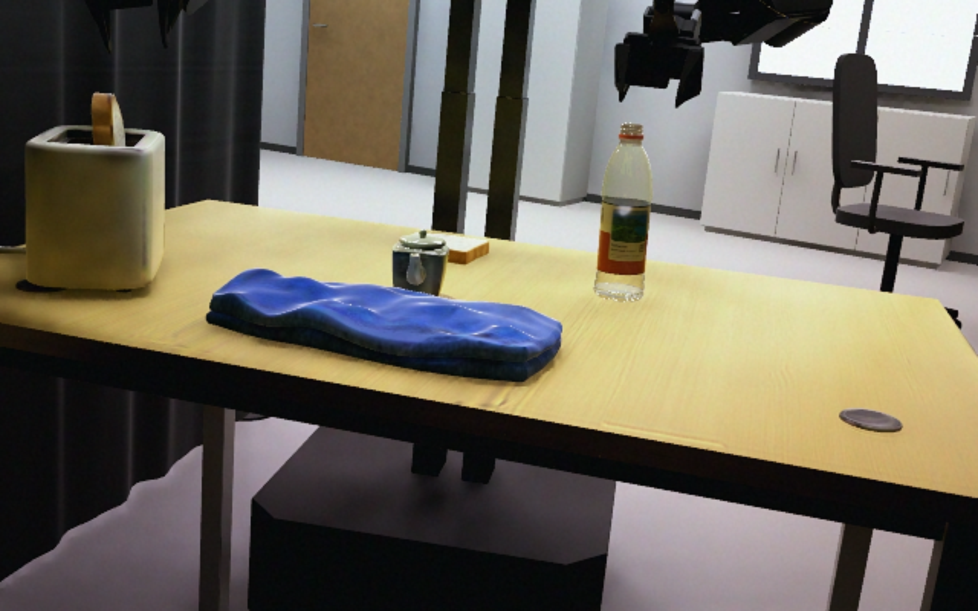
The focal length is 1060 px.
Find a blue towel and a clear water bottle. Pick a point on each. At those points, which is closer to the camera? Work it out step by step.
Blue towel: pixel (249, 295), depth ≈ 108.1 cm
Clear water bottle: pixel (622, 229), depth ≈ 132.3 cm
Comparison: 108.1 < 132.3
Closer: blue towel
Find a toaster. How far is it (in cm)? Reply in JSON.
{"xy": [101, 220], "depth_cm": 113.0}
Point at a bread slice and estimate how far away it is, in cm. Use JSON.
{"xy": [104, 110], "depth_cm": 114.2}
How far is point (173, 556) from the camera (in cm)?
209.9
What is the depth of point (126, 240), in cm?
114.2
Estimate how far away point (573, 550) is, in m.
1.723
